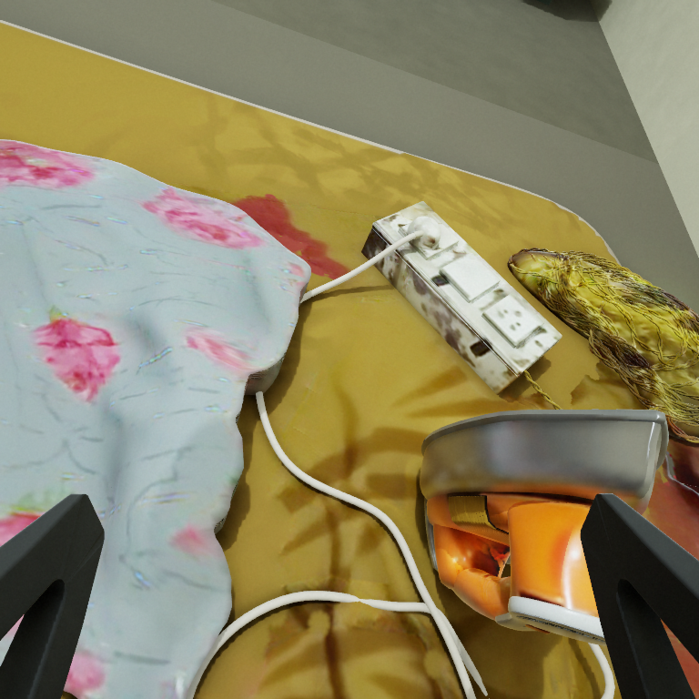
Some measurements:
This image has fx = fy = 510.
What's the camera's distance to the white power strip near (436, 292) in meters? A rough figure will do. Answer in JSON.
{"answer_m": 0.52}

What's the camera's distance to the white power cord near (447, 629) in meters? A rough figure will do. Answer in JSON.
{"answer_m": 0.37}

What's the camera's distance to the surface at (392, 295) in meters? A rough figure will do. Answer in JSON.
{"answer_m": 0.55}

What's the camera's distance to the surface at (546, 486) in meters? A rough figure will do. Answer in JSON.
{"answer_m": 0.26}

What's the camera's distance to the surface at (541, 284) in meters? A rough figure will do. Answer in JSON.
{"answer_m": 0.61}

